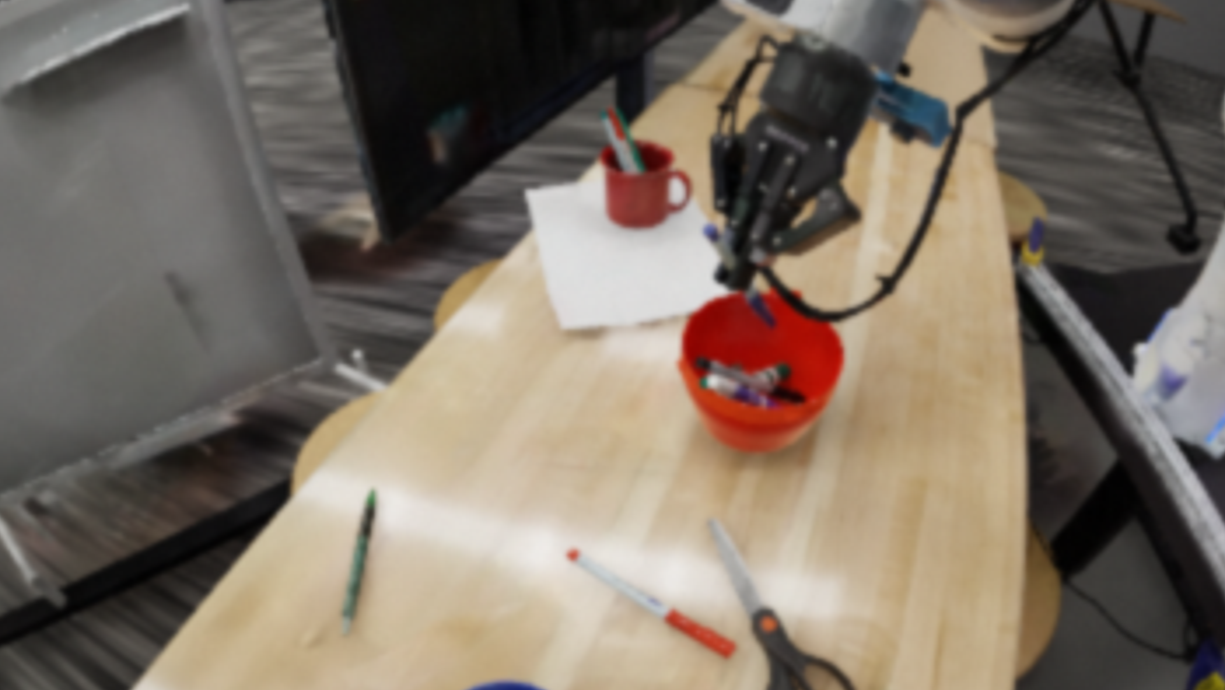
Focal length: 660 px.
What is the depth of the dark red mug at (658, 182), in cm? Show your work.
True size ≈ 9.9 cm
Endpoints: (605, 189), (689, 179)
Size in the image = √((689 - 605)² + (189 - 179)²) = 85 px
Depth = focal length × true size / size in the image = 660 × 9.9 / 85 = 76.9 cm
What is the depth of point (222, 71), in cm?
113.6
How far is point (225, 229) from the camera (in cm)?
130.9
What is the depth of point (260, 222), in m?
1.35
